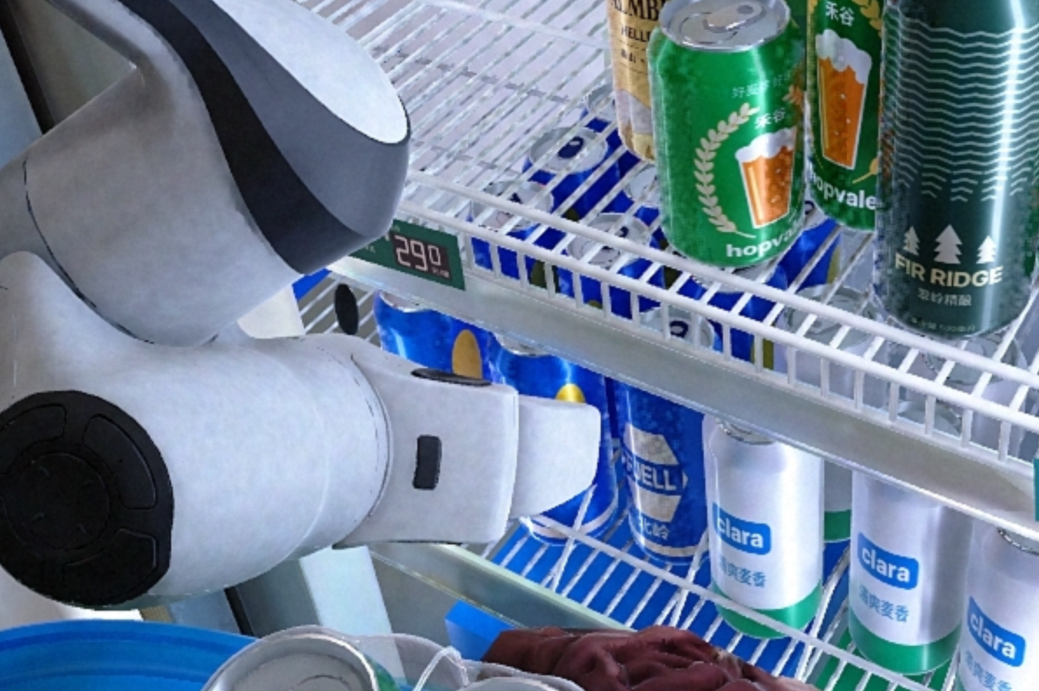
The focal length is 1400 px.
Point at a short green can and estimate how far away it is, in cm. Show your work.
Position in the image: (737, 100)
Endpoints: (653, 125), (805, 125)
Size in the image = 805 - 653 = 152 px
Physical size ≈ 6.4 cm
Depth = focal length · physical size / size in the image = 1400 · 6.4 / 152 = 58.9 cm
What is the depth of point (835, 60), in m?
0.58
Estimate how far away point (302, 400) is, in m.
0.51
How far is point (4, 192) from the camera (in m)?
0.49
